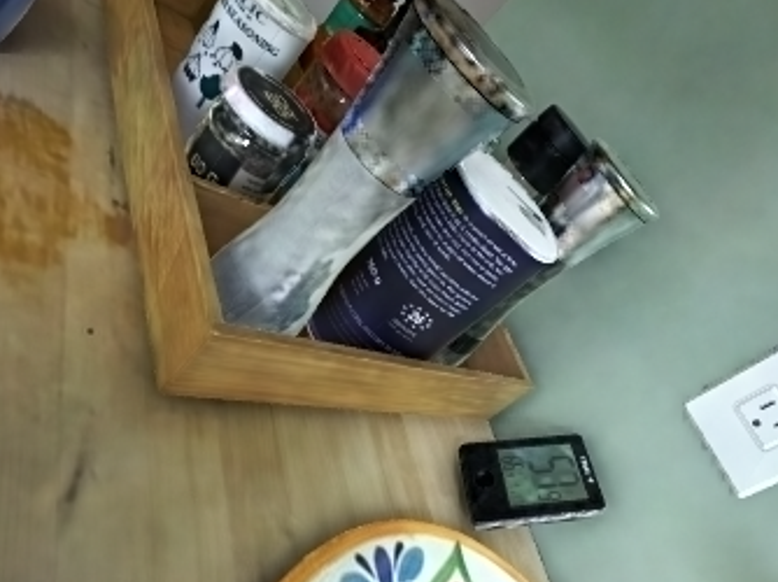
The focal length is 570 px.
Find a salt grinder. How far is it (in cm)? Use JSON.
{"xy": [269, 271], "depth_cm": 27.0}
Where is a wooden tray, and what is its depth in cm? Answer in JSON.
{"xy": [227, 357], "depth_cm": 25.9}
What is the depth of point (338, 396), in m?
0.333
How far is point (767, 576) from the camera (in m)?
0.325
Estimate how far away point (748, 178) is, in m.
0.378
